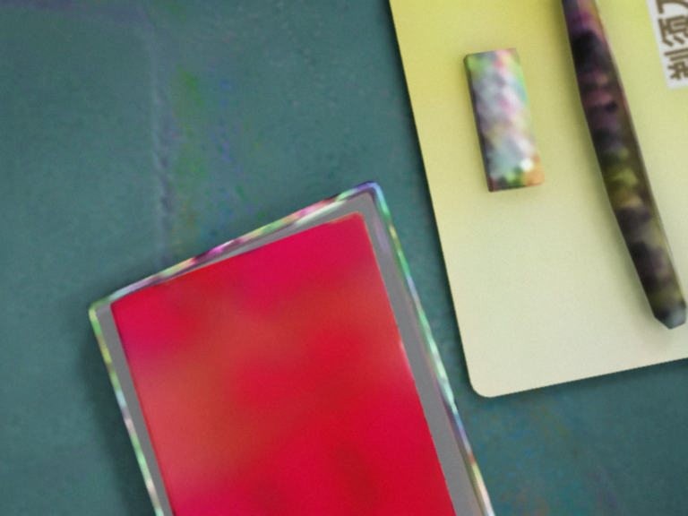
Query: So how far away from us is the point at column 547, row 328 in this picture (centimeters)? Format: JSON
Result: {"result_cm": 34.7}
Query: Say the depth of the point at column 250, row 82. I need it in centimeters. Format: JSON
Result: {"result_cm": 35.0}
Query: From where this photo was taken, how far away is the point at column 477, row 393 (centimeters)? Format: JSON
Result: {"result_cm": 34.2}
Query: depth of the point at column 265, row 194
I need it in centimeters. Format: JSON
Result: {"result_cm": 34.6}
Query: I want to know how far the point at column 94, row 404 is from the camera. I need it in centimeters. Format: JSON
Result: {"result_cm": 33.0}
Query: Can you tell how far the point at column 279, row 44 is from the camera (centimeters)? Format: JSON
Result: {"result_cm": 35.3}
